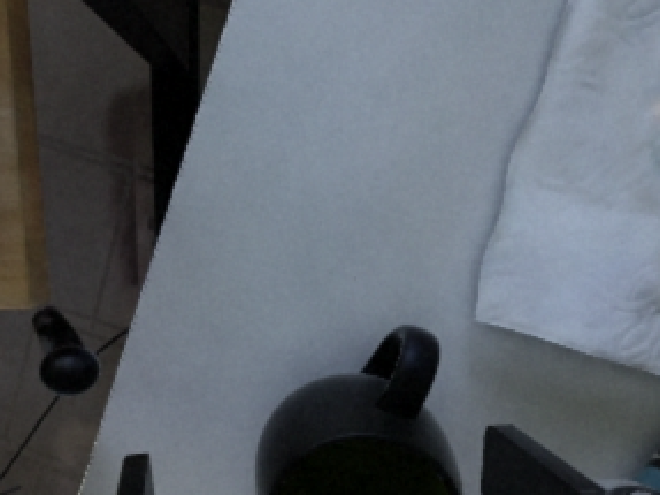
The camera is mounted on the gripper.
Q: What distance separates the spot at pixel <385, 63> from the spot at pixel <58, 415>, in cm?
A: My estimate is 103.6 centimeters.
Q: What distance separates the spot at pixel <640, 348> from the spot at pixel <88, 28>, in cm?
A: My estimate is 101.8 centimeters.
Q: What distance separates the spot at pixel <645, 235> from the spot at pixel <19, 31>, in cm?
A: My estimate is 34.9 centimeters.
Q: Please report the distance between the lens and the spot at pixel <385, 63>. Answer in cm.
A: Approximately 36.9 centimeters.
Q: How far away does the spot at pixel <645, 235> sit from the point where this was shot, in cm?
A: 38.0 centimeters or so.
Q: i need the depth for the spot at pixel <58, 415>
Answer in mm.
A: Around 1114 millimeters.
